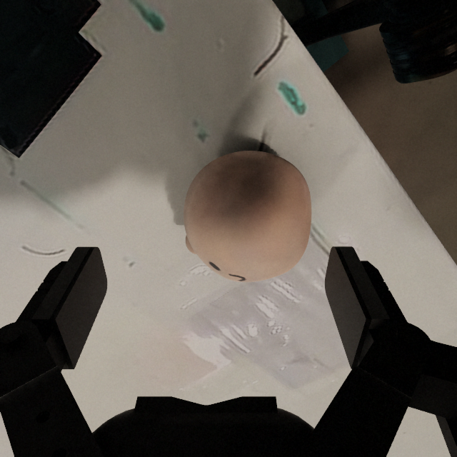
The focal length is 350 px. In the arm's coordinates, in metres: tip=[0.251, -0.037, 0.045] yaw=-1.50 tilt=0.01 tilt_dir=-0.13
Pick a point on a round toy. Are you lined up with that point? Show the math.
Round toy: at (256, 196)
Going straight down, the gripper lands at: (220, 165)
Error right in the picture ≈ 0.021 m
Error up in the picture ≈ -0.011 m
Picture right, in the arm's axes = (cos(yaw), sin(yaw)) = (cos(-1.50), sin(-1.50)) = (0.071, -0.997)
Picture up, in the arm's axes = (-sin(yaw), cos(yaw)) = (0.997, 0.071)
Move = error right × picture right + error up × picture up = 0.021 × (0.071, -0.997) + (-0.011) × (0.997, 0.071) = (-0.009, -0.022) m
Target = tip + move = (0.251, -0.037) + (-0.009, -0.022) = (0.242, -0.059) m
Length of the move = √((-0.009)² + (-0.022)²) = 0.024 m
Lined up (within 0.02 m)? 0.024 ≥ 0.02, so no
